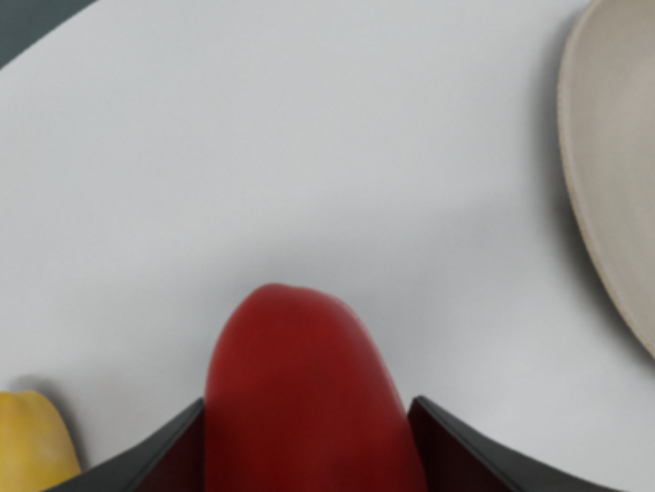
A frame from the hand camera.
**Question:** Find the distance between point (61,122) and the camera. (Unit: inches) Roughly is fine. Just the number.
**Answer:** 9

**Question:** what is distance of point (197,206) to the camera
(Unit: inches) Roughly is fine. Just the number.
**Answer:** 8

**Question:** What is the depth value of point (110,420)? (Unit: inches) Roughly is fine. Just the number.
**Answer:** 8

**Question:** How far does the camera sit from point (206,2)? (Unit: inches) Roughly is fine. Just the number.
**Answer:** 9

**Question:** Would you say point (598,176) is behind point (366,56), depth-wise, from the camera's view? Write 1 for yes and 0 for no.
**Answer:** 0

